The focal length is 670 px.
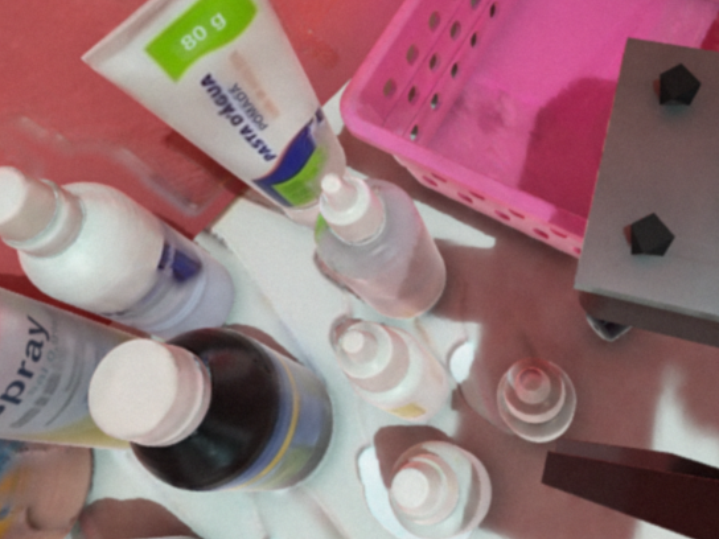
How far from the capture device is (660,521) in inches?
3.83

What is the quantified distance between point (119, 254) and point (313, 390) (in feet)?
0.270

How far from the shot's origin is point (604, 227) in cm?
6.1

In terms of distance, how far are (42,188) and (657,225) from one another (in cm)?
19.0

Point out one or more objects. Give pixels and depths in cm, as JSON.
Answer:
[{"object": "white bottle", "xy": [151, 263], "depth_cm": 23.4}, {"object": "white ointment tube", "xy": [189, 54], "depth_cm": 19.6}]

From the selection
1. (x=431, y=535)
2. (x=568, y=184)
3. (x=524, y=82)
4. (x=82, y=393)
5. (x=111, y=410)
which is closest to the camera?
(x=111, y=410)

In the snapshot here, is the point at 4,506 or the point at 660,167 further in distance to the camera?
the point at 4,506

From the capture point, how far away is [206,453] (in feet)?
0.652

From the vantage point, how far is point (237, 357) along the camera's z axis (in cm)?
20.8

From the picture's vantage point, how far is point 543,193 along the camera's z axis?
267 mm

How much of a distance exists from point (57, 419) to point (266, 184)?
10.5cm

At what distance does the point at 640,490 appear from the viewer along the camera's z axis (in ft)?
0.341

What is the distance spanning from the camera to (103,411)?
0.184 metres

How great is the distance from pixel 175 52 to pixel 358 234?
74 mm

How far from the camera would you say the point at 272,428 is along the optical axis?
20.9 centimetres

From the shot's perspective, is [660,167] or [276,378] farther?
[276,378]

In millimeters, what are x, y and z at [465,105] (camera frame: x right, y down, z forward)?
(47, -73, 290)

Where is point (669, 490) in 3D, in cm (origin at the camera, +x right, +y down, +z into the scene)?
(4.7, 3.3, 9.7)
